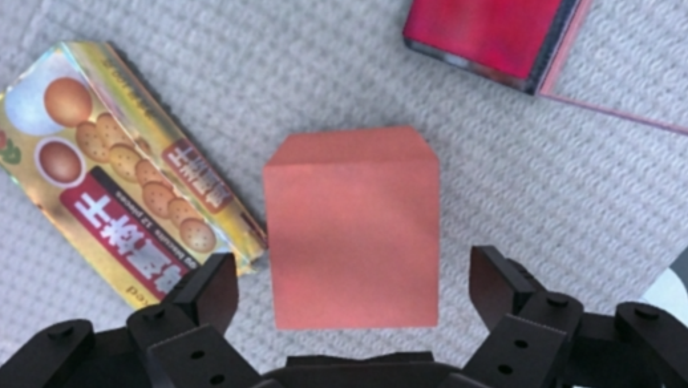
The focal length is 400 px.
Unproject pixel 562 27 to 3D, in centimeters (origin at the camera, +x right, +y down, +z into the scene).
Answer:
(11.2, -8.5, 19.8)

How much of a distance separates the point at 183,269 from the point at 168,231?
0.077ft

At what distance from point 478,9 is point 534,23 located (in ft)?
0.096

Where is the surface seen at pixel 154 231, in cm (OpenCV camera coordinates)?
(-10.3, 2.1, 22.0)

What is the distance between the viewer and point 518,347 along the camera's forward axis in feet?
0.245

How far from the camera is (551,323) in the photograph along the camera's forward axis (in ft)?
0.296

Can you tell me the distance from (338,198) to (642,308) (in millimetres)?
103

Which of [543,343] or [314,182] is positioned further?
[314,182]

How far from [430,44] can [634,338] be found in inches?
6.17

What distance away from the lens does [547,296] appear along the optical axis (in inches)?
3.88

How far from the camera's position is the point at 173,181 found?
0.694 ft

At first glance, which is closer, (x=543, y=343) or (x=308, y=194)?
(x=543, y=343)

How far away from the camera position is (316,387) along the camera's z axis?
0.075 meters

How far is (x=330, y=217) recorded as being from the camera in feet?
0.534

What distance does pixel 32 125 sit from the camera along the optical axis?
7.95 inches

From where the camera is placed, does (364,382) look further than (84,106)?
No

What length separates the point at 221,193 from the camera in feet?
0.734
